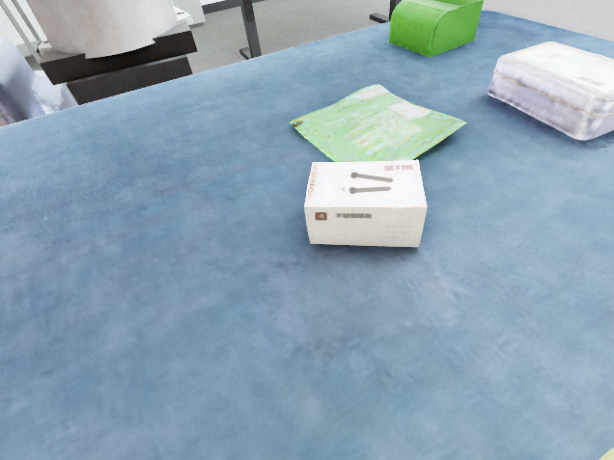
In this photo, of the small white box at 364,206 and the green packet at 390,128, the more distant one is the green packet.
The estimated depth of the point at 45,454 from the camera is 124 mm.
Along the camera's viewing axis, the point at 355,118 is 255 mm out.
